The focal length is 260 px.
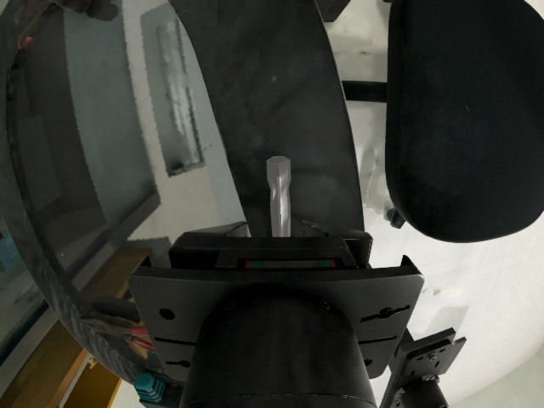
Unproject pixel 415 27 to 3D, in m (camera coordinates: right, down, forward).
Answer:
(0.181, -0.223, 0.235)

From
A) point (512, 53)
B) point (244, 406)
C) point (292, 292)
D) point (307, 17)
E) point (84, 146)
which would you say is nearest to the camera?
point (244, 406)

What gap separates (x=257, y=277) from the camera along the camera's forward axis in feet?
0.24

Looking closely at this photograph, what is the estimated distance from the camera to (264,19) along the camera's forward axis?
0.492 feet

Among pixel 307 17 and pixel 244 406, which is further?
pixel 307 17

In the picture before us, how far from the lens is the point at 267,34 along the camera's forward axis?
0.15m

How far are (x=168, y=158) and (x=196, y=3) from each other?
12.4 cm

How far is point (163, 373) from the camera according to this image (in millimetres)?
281

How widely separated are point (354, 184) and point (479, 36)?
0.33 meters

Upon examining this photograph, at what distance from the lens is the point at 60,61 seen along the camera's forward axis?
0.507 feet

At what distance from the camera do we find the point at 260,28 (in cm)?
15.2

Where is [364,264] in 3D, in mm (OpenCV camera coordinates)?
(40, 26, 103)

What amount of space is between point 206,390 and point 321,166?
16.6cm

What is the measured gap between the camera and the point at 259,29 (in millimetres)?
153

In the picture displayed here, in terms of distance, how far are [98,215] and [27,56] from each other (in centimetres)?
19.6

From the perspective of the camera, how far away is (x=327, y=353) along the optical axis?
5.4 cm

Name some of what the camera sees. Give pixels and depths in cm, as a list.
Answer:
- red handled pliers (86,318): 23.1 cm

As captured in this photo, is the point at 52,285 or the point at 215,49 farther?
the point at 52,285
